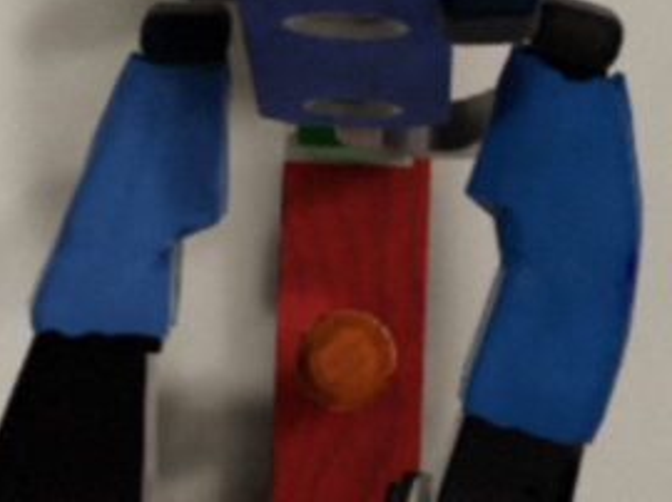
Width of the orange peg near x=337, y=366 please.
1.5 centimeters.
